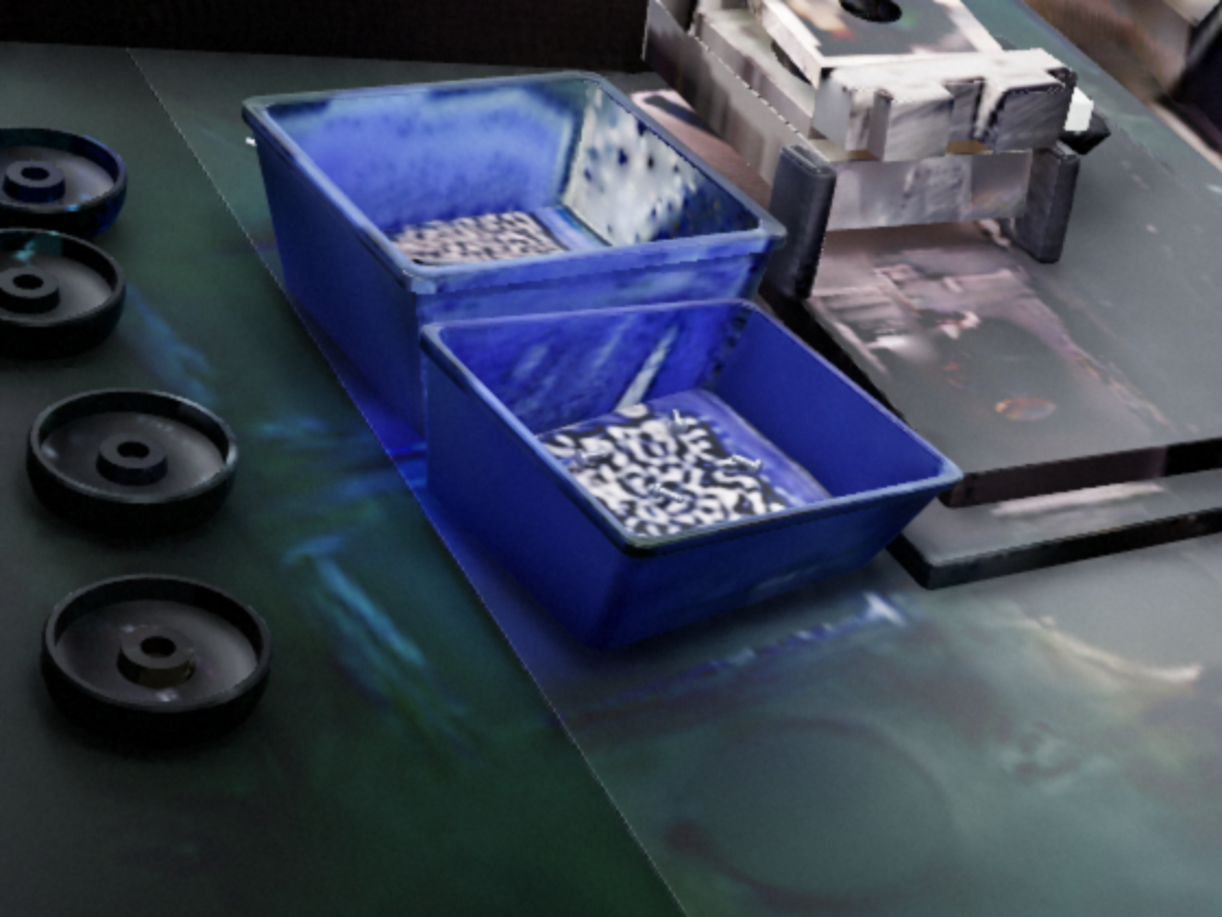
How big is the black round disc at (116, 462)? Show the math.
Real span ≈ 6.3 cm
Opposite edges: (26, 462), (237, 462)
Span in the image = 237 - 26 = 211 px
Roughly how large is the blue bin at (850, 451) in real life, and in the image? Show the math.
Real span ≈ 15.9 cm
Opposite edges: (431, 493), (938, 451)
Span in the image = √((938 - 431)² + (493 - 451)²) = 509 px
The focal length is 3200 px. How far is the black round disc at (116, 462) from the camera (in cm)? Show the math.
Depth = focal length · real span / span in the image = 3200 · 6.3 / 211 = 95.5 cm
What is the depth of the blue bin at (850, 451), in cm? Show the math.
Depth = focal length · real span / span in the image = 3200 · 15.9 / 509 = 100.0 cm
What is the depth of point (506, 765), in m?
0.899
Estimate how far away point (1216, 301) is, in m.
1.170
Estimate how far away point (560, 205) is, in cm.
117.2
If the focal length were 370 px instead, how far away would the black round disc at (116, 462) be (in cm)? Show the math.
Depth = focal length · real span / span in the image = 370 · 6.3 / 211 = 11.0 cm
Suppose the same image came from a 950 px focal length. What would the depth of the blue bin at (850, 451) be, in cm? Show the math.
Depth = focal length · real span / span in the image = 950 · 15.9 / 509 = 29.7 cm
